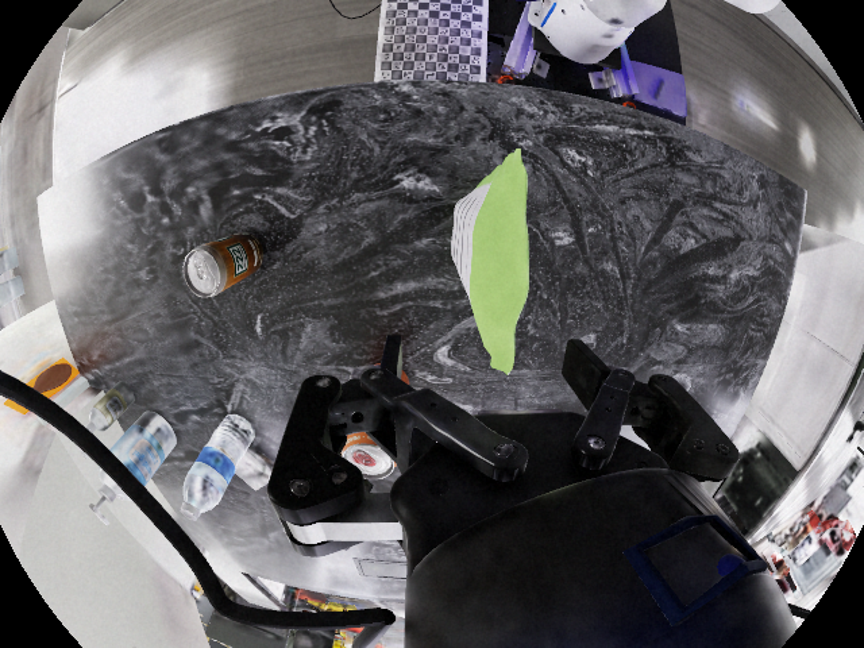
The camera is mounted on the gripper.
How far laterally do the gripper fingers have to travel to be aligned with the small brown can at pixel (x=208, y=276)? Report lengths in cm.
left by 26.2 centimeters

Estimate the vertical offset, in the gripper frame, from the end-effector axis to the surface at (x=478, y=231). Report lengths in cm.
up by 5.3 centimeters

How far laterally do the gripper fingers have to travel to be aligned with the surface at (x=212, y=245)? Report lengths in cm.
left by 26.0 centimeters

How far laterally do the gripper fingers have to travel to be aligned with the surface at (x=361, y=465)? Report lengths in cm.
left by 10.1 centimeters

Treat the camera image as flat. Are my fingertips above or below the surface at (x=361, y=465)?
above

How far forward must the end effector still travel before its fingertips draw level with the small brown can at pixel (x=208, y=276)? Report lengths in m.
0.133 meters

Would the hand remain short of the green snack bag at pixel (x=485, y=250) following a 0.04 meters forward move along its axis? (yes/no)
yes

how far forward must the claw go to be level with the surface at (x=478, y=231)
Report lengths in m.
0.078 meters

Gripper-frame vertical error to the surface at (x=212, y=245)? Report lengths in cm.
up by 4.7 centimeters

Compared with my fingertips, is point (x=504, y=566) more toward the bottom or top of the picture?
bottom

